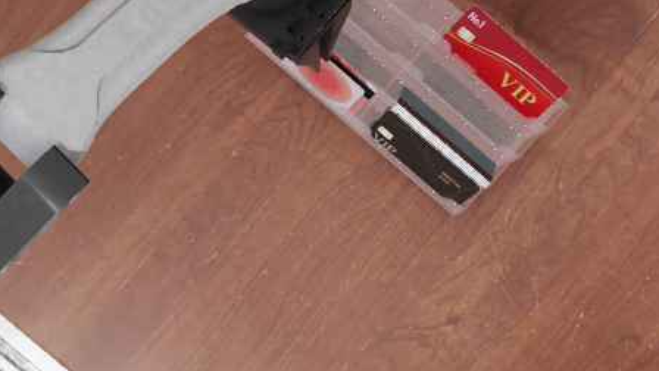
**What depth would a depth sensor at the camera report for the red credit card at (x=527, y=77) (meters)?**
1.30 m

**Estimate how far from the lens the spot at pixel (x=271, y=190) is. In meters, please.**
1.39 m

**What distance is the spot at pixel (x=419, y=261) from the camera at (meters)?**
1.40 m

**In this picture, how far from the camera is the spot at pixel (x=631, y=321) (meters)?**
1.41 m

**Is the spot at pixel (x=169, y=342) more distant from the camera than 0.7 m?**
yep

**Give an estimate of the distance between the spot at pixel (x=419, y=261) and the red credit card at (x=527, y=77). In meters, please.**
0.17 m

**How far are the spot at pixel (x=409, y=180) and the spot at pixel (x=191, y=361) from each other (meters)?**
0.20 m

**I'd like to know the distance between the spot at pixel (x=652, y=36) and the spot at pixel (x=169, y=342). In meters, please.**
0.41 m

